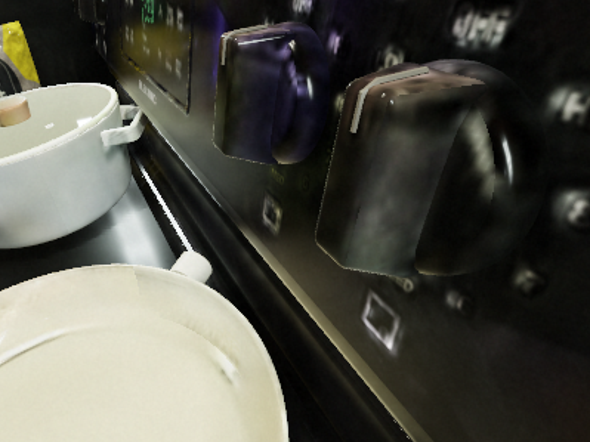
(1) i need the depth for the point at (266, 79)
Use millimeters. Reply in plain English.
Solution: I'd estimate 151 millimetres.
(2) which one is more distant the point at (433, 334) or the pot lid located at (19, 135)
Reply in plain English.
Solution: That's the pot lid located at (19, 135).
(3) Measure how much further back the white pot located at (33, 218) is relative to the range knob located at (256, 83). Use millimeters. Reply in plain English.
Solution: That's about 268 millimetres.
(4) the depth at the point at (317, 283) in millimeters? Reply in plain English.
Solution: About 170 millimetres from the camera.
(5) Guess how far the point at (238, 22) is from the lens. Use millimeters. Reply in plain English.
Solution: I'd estimate 200 millimetres.
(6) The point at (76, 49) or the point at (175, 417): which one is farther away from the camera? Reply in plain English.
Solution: The point at (76, 49) is further.
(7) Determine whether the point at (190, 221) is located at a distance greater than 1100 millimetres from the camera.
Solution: No.
